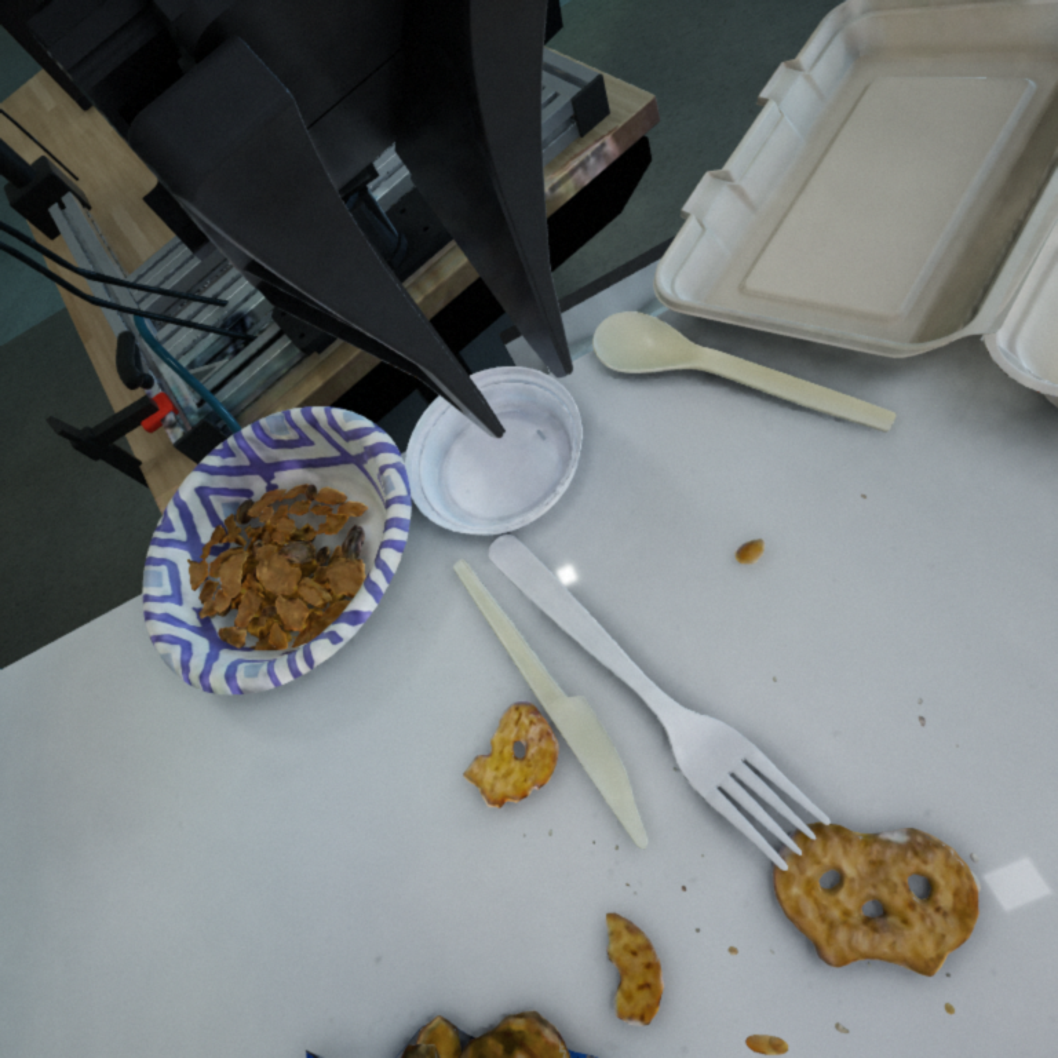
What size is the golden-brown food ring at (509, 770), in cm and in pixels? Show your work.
Real size ≈ 3.9 cm
Edges: (476, 786), (549, 727)
Apparent size = √((549 - 476)² + (786 - 727)²) = 94 px
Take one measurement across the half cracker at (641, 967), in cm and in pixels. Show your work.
Real size ≈ 1.5 cm
Edges: (618, 970), (661, 965)
Apparent size = √((661 - 618)² + (970 - 965)²) = 43 px
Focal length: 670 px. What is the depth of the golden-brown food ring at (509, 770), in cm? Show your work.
Distance from the camera = focal length · real size / apparent size = 670 · 3.9 / 94 = 27.8 cm
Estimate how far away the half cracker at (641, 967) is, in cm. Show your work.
Distance from the camera = focal length · real size / apparent size = 670 · 1.5 / 43 = 23.4 cm
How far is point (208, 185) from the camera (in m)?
0.09
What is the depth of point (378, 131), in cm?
16.9
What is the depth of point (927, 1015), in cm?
20.7
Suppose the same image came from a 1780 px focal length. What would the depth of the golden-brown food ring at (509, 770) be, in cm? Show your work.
Distance from the camera = focal length · real size / apparent size = 1780 · 3.9 / 94 = 73.9 cm
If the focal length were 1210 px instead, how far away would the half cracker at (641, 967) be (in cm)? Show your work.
Distance from the camera = focal length · real size / apparent size = 1210 · 1.5 / 43 = 42.2 cm
